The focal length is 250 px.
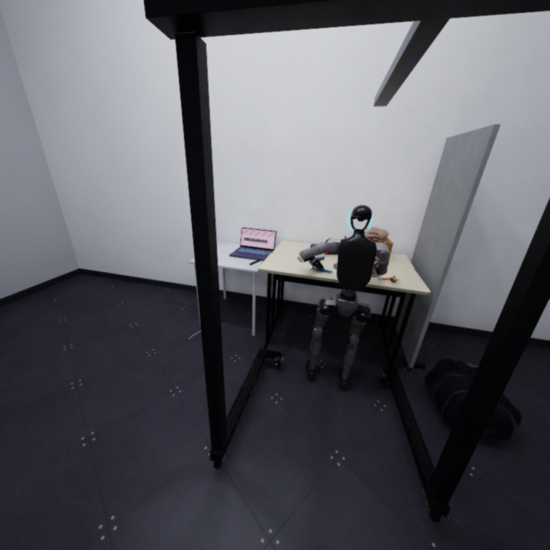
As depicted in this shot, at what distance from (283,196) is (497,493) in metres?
2.396

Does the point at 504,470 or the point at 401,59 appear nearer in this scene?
the point at 401,59

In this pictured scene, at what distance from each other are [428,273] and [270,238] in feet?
4.477

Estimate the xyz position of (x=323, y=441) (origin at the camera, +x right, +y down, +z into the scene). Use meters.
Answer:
(0.284, 0.978, 1.442)

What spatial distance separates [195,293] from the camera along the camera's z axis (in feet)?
9.832

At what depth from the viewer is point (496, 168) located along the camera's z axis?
189.8 centimetres

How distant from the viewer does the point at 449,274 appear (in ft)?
7.477

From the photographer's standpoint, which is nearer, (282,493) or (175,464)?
(282,493)

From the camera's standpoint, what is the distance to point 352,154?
6.824 ft

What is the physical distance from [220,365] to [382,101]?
4.528 feet

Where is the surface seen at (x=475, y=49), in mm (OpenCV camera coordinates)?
(1369, -1540, 1673)

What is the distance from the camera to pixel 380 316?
2.585 metres

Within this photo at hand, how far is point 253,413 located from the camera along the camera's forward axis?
1584mm

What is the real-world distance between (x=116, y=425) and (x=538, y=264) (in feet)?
6.811

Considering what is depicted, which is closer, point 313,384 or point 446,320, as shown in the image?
point 313,384

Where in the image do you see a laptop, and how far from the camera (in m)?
[268, 242], 2.405 m

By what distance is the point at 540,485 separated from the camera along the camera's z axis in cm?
128.5

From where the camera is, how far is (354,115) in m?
1.973
